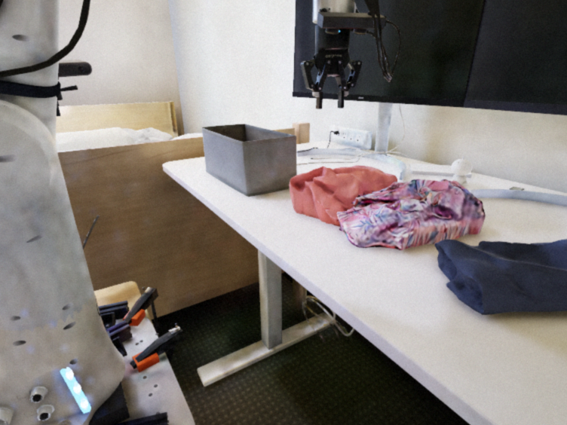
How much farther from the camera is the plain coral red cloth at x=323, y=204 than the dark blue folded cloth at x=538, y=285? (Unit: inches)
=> Roughly 9.2 inches.
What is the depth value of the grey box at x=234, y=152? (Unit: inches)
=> Roughly 31.4 inches.
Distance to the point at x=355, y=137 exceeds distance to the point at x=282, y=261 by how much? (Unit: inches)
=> Roughly 30.2 inches.
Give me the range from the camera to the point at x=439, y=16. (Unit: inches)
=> Roughly 32.2 inches.
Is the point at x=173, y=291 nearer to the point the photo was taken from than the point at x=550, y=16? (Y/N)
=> N.
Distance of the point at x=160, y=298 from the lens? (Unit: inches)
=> Roughly 54.3 inches.
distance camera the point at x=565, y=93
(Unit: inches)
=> Roughly 24.7 inches.
